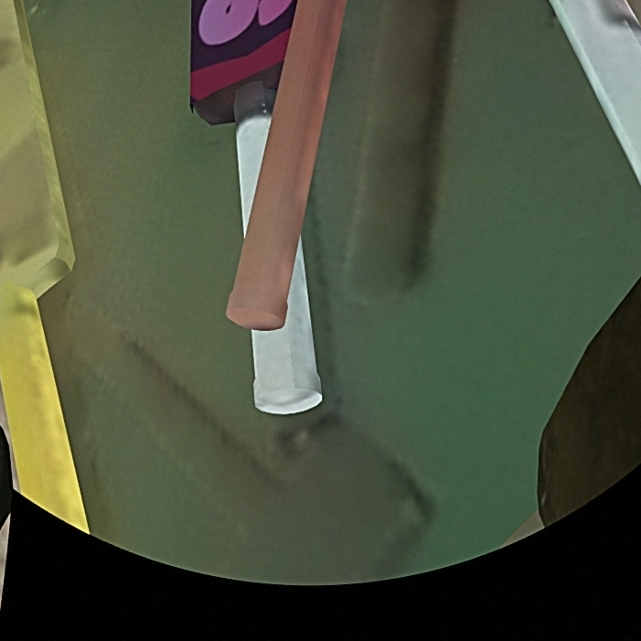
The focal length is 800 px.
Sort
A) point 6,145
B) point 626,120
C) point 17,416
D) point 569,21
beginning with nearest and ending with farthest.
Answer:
point 626,120 < point 569,21 < point 17,416 < point 6,145

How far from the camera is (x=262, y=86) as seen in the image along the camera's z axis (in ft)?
1.599

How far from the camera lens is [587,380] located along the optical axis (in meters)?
0.082

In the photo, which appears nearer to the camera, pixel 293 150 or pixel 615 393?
pixel 615 393

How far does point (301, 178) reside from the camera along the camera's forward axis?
16.42 inches

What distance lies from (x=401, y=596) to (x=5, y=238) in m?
0.610

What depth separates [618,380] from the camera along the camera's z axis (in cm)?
7.5

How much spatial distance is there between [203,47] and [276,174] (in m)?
0.169

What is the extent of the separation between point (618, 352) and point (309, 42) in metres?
0.400

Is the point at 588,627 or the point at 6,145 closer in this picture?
the point at 588,627

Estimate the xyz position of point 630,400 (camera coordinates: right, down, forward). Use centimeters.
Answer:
(2.8, 0.7, 7.2)

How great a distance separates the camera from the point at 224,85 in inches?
19.84

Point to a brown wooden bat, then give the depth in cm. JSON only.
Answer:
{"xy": [301, 110], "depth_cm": 42.7}

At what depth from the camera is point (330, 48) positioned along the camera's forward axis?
0.447 meters

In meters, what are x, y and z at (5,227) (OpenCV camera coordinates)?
(-0.231, -0.069, 0.584)

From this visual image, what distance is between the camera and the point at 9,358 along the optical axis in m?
0.514

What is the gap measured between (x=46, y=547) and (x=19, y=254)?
0.587m

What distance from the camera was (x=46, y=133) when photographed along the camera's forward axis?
64.8cm
